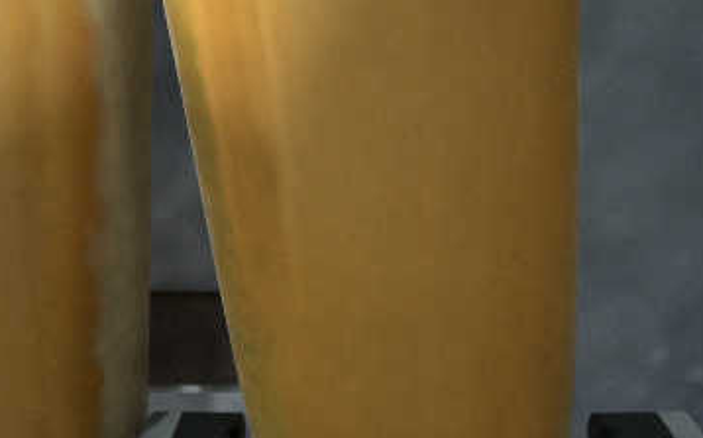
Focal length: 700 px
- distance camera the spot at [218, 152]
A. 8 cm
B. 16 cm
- A
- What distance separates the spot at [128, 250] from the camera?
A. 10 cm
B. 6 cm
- A
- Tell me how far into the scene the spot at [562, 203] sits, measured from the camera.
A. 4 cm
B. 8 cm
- B
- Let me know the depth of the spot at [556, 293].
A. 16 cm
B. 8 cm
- B
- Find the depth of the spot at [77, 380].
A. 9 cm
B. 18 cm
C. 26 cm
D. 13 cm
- A
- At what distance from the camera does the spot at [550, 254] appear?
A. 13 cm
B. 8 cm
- B
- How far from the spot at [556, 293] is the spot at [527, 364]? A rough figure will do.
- 1 cm.
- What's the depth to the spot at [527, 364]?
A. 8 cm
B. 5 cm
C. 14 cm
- A
